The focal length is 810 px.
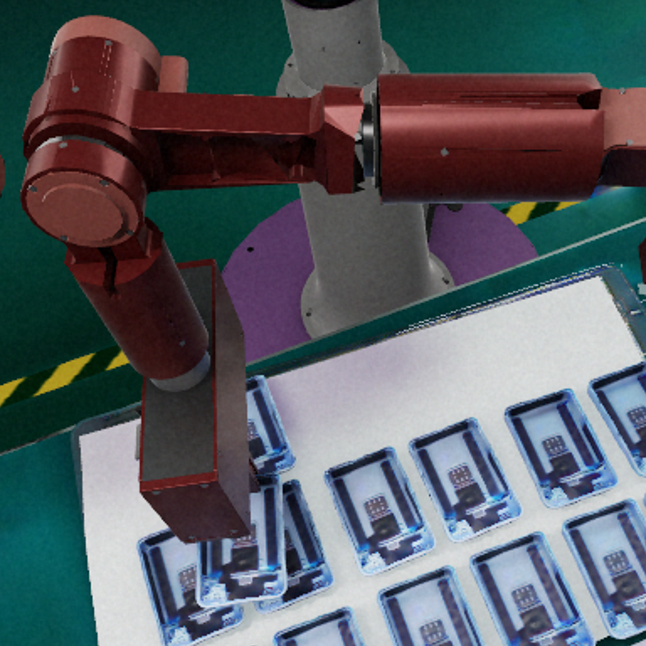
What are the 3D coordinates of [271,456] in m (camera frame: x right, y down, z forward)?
(-0.043, 0.116, 0.699)

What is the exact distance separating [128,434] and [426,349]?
27.7 cm

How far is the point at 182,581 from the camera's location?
0.645 meters

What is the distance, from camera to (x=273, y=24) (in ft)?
7.634

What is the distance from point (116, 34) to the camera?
1.373 ft

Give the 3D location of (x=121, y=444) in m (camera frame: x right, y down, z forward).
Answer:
(-0.175, 0.110, 0.732)

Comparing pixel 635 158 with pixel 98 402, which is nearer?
pixel 635 158

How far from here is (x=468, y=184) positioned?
1.267 feet

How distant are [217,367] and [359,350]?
0.887ft

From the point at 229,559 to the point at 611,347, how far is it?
38.2 centimetres

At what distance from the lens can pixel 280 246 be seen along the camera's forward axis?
4.720 feet

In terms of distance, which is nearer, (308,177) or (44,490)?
(308,177)

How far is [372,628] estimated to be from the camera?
1.962 feet

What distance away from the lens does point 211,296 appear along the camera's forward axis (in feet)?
1.730

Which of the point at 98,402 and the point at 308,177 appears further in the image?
the point at 98,402

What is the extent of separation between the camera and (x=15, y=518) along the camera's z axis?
71.1cm

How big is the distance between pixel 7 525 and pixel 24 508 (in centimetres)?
1.9
